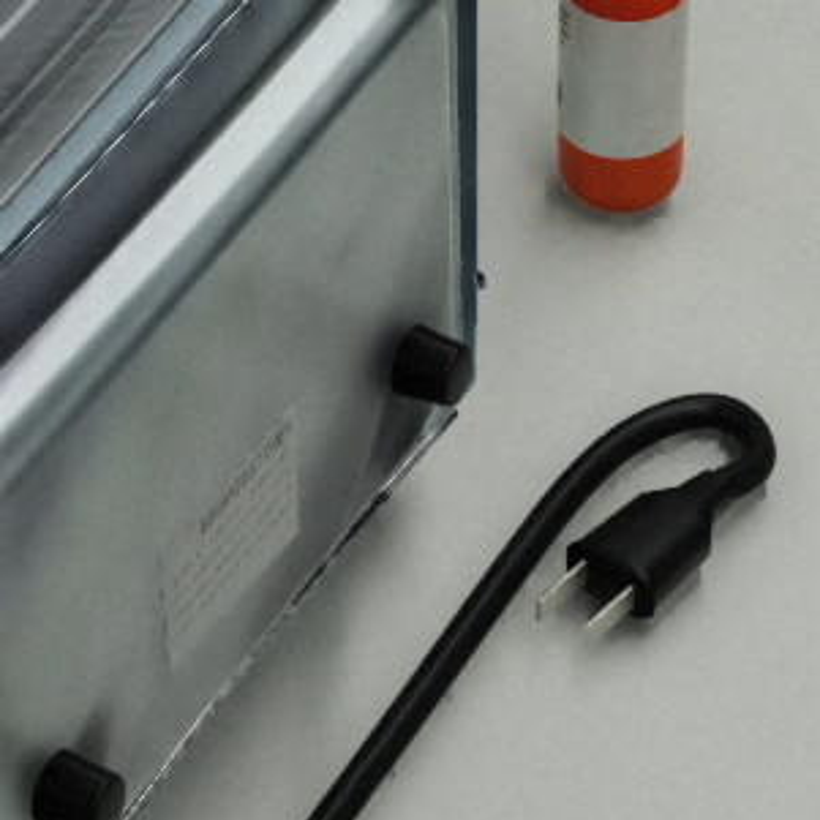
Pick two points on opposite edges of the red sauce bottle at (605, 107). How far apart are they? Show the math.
Actual size ≈ 2.9 cm
Edges: (555, 107), (685, 107)
Size in pixels = 685 − 555 = 130 px
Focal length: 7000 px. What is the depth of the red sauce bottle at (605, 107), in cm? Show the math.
Distance = focal length × actual size ÷ size in pixels = 7000 × 2.9 ÷ 130 = 156.2 cm
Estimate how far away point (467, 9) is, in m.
1.44
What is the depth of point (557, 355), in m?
1.55
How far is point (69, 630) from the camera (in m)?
1.31
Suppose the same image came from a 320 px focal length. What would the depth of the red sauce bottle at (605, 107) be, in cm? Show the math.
Distance = focal length × actual size ÷ size in pixels = 320 × 2.9 ÷ 130 = 7.1 cm
